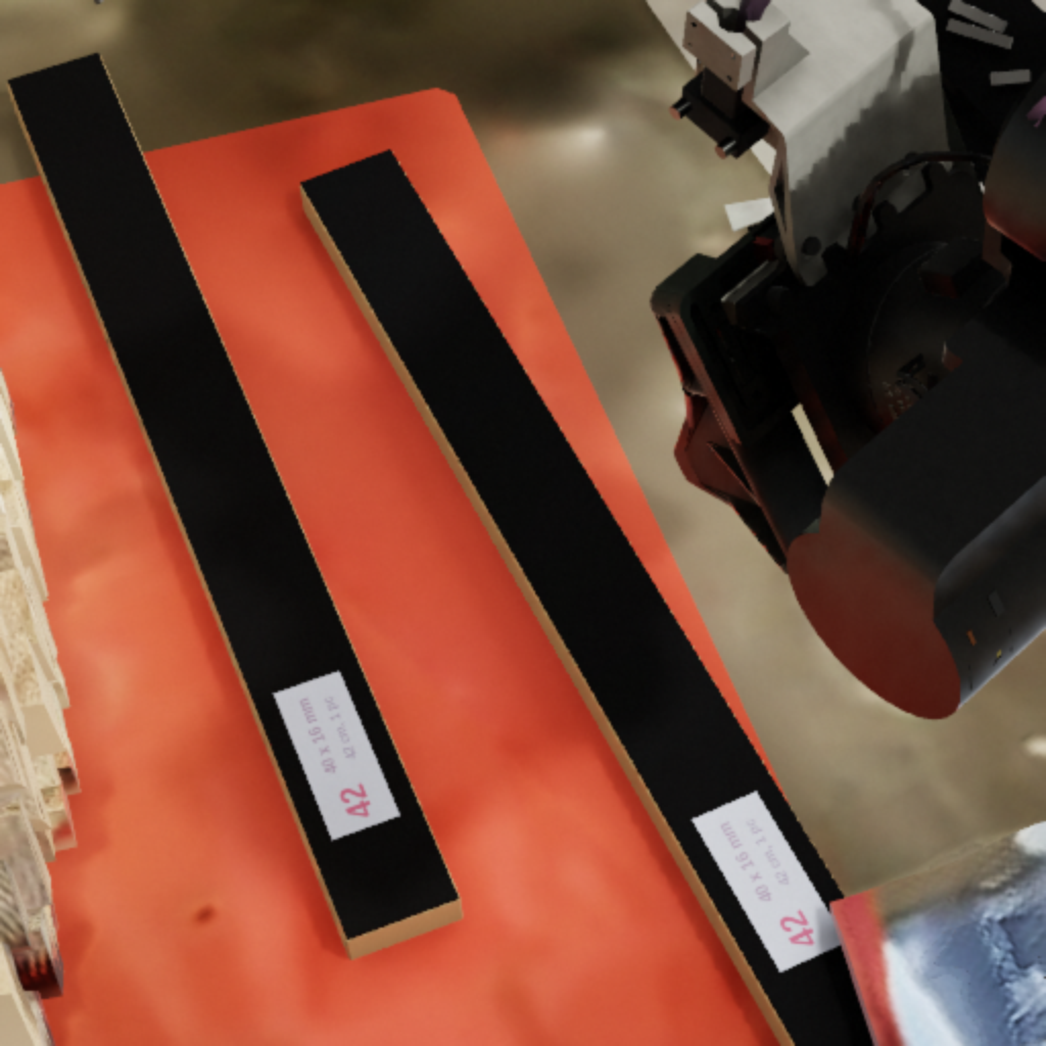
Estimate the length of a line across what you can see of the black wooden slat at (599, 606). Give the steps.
Actual size ≈ 4.2 cm
Opposite edges: (547, 636), (651, 577)
Size in pixels = √((651 - 547)² + (636 - 577)²) = 120 px
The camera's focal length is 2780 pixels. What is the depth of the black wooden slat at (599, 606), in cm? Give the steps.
Distance from the camera = focal length · actual size / size in pixels = 2780 · 4.2 / 120 = 97.3 cm
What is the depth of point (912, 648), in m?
0.66
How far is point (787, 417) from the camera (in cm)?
77.9
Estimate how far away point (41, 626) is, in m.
0.91
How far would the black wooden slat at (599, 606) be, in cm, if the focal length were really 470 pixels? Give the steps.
Distance from the camera = focal length · actual size / size in pixels = 470 · 4.2 / 120 = 16.4 cm
